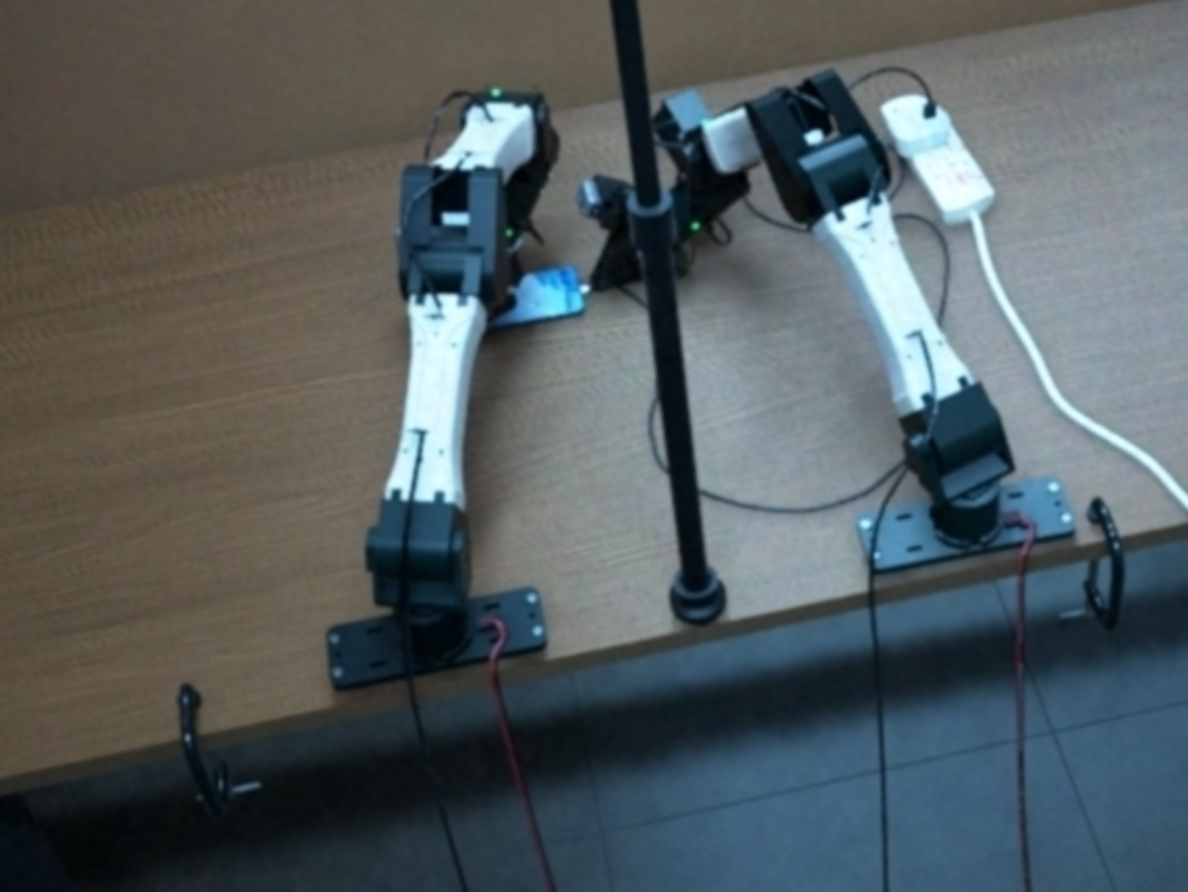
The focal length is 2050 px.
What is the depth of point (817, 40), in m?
2.476
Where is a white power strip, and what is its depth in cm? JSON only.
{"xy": [956, 198], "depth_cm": 226.5}
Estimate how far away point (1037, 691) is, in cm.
272.0
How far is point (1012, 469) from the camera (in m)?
1.889
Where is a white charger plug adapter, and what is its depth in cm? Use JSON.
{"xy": [923, 137], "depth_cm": 230.5}
